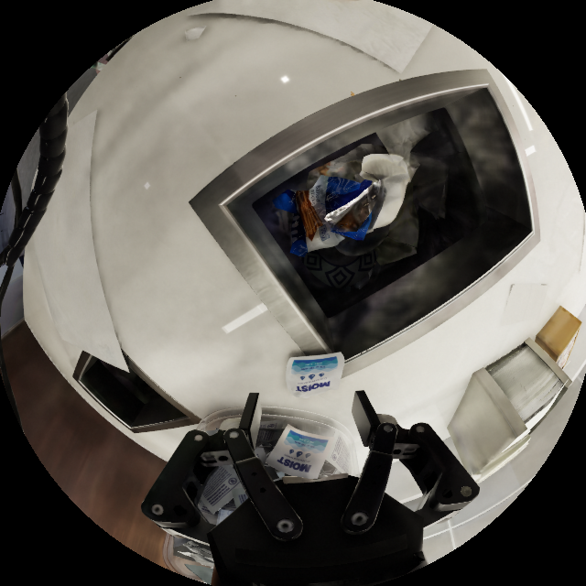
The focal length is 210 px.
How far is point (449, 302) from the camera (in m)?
0.142
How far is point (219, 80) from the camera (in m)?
0.078
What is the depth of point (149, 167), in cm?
10.3
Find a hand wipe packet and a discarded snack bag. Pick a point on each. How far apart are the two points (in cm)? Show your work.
Hand wipe packet: at (298, 375), depth ~ 16.8 cm
Discarded snack bag: at (320, 200), depth ~ 26.2 cm
Gap across the image ~ 19.7 cm
Depth gap = 26.2 - 16.8 = 9.4 cm
Straight-line distance = sqrt(gap across the image**2 + depth gap**2) = sqrt(19.7**2 + 9.4**2) = 21.8 cm
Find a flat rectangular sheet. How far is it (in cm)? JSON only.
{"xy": [522, 299], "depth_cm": 13.7}
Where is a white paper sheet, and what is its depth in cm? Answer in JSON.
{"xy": [81, 312], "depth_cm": 15.7}
